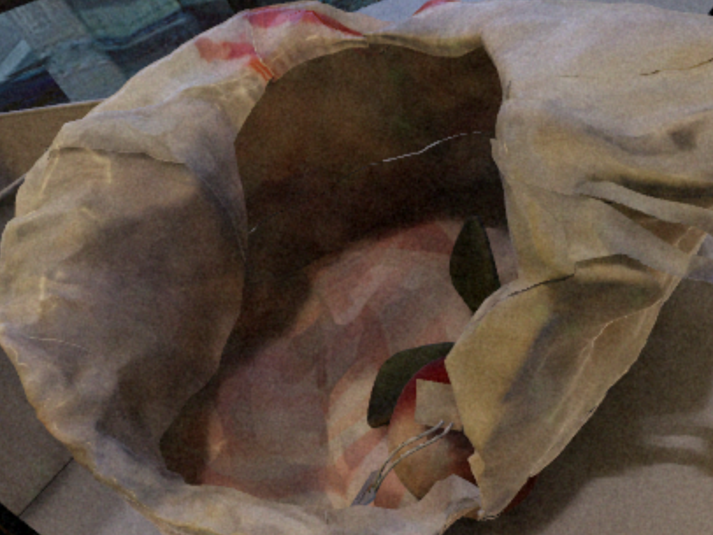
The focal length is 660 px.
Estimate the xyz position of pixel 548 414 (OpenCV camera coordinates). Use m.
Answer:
(0.066, 0.051, 0.222)

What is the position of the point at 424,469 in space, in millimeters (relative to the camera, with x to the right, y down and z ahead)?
(29, 86, 278)

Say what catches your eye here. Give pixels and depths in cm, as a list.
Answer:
- cream bag (273, 107): 46.9 cm

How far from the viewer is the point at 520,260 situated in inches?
7.26

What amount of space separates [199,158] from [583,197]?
243 millimetres

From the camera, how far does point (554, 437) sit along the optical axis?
238 millimetres

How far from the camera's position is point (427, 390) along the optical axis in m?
0.27

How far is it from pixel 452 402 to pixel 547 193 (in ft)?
0.39

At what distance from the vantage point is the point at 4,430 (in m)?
0.44

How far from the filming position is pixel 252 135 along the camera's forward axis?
0.48 meters

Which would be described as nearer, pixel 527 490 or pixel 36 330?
pixel 527 490

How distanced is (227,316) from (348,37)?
0.598 ft

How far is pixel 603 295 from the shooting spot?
182 millimetres

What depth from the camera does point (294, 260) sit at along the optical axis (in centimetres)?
51.1

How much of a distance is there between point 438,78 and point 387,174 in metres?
0.09

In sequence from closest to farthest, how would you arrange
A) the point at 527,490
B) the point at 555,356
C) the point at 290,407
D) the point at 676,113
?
the point at 676,113 → the point at 555,356 → the point at 527,490 → the point at 290,407

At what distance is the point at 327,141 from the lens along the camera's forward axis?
0.50m

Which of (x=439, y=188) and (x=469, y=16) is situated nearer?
(x=469, y=16)
